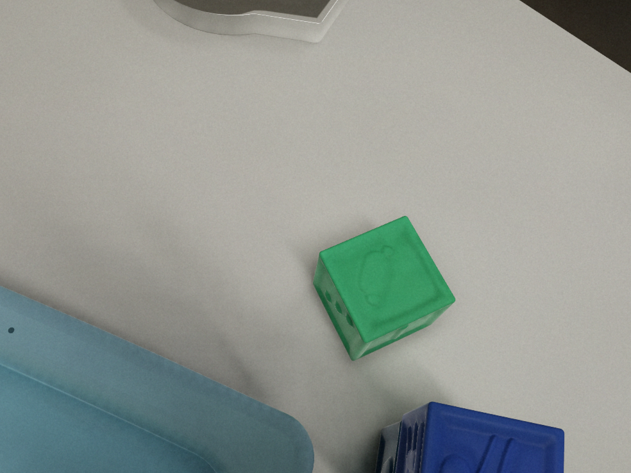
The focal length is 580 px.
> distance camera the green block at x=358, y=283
30.1 cm.
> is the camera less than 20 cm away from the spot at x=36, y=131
No.
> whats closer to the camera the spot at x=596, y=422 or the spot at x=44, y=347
The spot at x=44, y=347.
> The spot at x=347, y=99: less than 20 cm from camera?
No.
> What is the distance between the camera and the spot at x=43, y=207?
36.0 cm.
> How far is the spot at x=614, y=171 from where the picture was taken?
40.1 cm.
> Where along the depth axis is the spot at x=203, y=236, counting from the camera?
36.1 cm.
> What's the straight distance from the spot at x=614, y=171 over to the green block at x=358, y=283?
21.9 cm.
